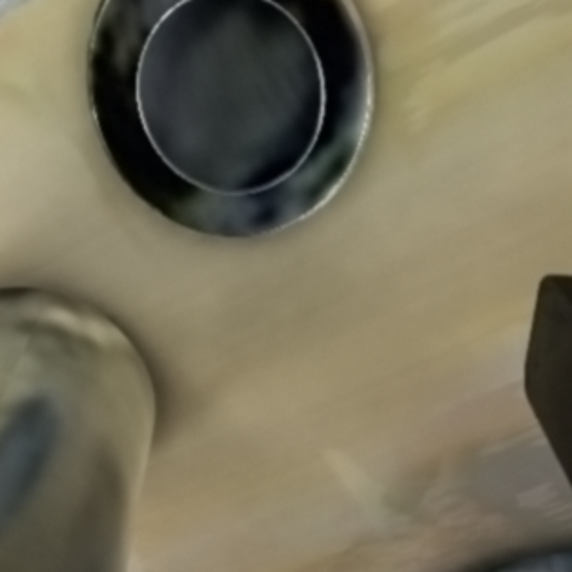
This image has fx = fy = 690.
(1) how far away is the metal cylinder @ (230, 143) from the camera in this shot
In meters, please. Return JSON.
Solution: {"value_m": 0.203}
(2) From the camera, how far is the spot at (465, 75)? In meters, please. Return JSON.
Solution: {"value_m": 0.200}
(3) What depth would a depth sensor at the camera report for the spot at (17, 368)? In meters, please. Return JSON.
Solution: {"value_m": 0.199}
